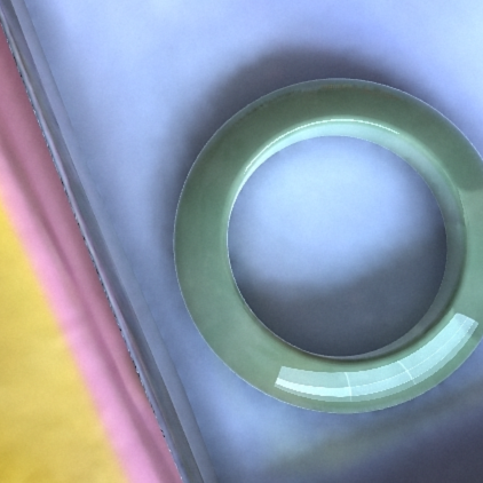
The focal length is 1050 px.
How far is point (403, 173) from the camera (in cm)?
27.7
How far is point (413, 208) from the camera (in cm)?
27.6
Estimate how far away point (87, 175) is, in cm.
27.1
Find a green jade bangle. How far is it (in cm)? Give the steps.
Pixel: (244, 150)
Endpoints: (341, 79), (341, 413)
Size in the image = 413 − 79 = 334 px
Physical size ≈ 8.2 cm
Depth = focal length × physical size / size in the image = 1050 × 8.2 / 334 = 25.8 cm
